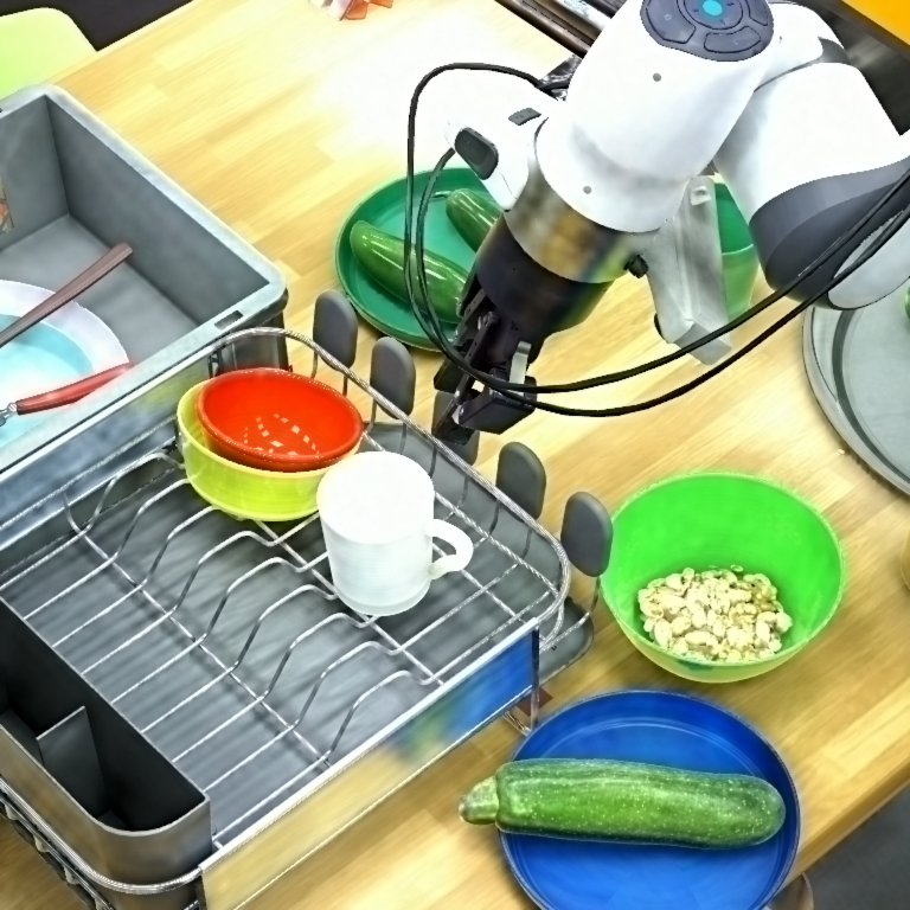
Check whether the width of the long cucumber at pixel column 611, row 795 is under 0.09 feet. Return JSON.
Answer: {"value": false}
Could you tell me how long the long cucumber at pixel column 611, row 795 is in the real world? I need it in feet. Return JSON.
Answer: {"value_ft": 0.6}
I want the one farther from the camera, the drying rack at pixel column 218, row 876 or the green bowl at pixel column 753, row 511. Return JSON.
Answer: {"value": "green bowl"}
